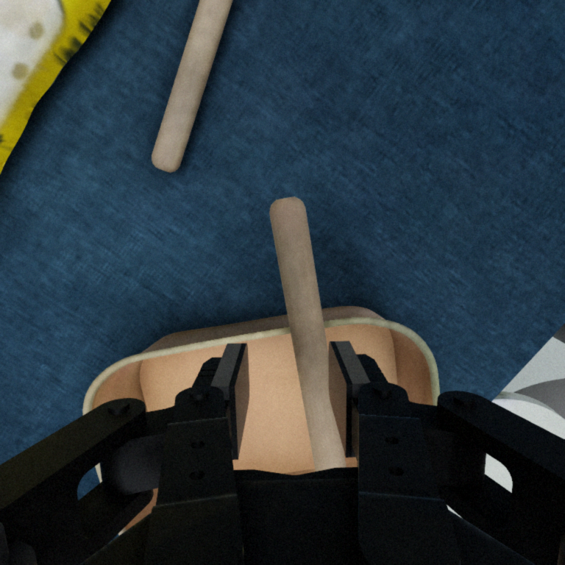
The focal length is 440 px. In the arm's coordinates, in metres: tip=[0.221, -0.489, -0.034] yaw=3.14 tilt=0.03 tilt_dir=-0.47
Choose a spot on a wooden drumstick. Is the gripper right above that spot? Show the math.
Wooden drumstick: at (210, 27)
Spot straight below the gripper: (289, 331)
Offset right in the image ≈ -0.035 m
Offset up in the image ≈ 0.139 m
Image right, in the arm's axes = (cos(yaw), sin(yaw)) = (cos(3.14), sin(3.14)) = (-1.000, 0.002)
Image up, in the arm's axes = (-sin(yaw), cos(yaw)) = (-0.002, -1.000)
Move = offset right · image right + offset up · image up = -0.035 · (-1.000, 0.002) + 0.139 · (-0.002, -1.000) = (0.035, -0.139) m
Goal = tip + move = (0.221, -0.489) + (0.035, -0.139) = (0.256, -0.628) m
Distance to move = √(0.035² + (-0.139)²) = 0.143 m
Lined up (within 0.02 m)? 0.143 ≥ 0.02, so no
